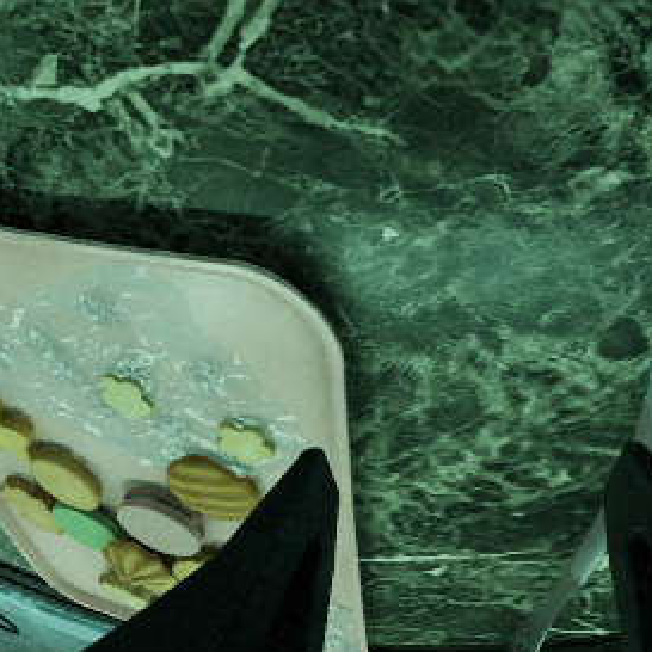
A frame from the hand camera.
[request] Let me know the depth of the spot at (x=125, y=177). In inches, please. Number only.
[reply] 6.3
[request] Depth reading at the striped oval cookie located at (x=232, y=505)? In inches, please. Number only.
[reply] 9.0
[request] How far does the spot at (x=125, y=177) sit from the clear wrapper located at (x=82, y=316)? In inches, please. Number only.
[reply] 2.3
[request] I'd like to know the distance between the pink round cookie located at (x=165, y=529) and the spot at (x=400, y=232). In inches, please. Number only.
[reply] 7.2
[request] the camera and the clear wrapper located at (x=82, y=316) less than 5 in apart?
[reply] No.
